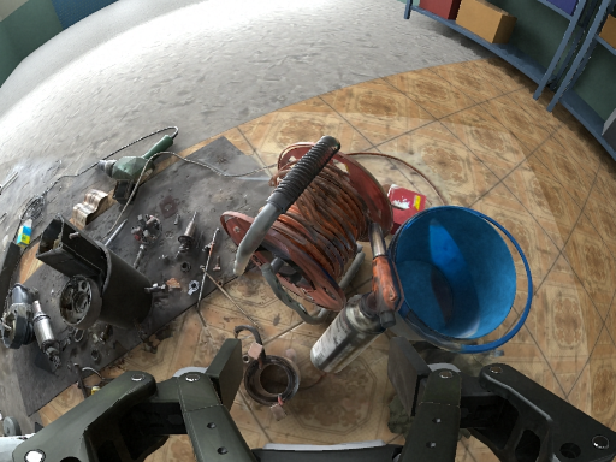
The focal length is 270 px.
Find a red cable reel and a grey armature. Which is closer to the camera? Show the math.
Red cable reel: at (304, 199), depth ≈ 37.1 cm
Grey armature: at (40, 317), depth ≈ 42.0 cm
Depths: 37.1 < 42.0
Closer: red cable reel
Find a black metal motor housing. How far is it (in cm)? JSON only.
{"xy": [84, 256], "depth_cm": 33.6}
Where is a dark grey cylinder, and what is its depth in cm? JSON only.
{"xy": [120, 311], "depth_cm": 40.9}
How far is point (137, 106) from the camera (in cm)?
88.2
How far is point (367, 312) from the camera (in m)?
0.339
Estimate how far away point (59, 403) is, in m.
0.370
